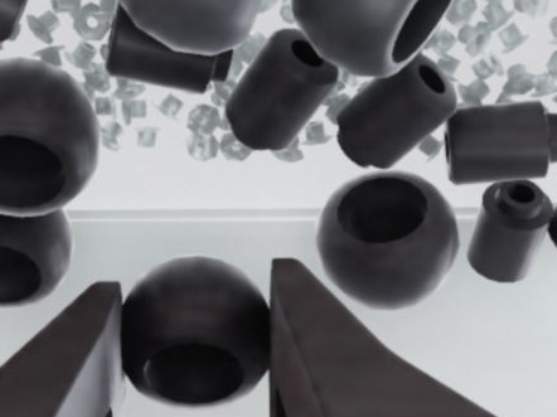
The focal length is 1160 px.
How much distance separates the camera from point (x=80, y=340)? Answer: About 4.0 inches.
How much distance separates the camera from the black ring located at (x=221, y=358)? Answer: About 5.2 inches.
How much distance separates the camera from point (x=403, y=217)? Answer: About 5.9 inches.
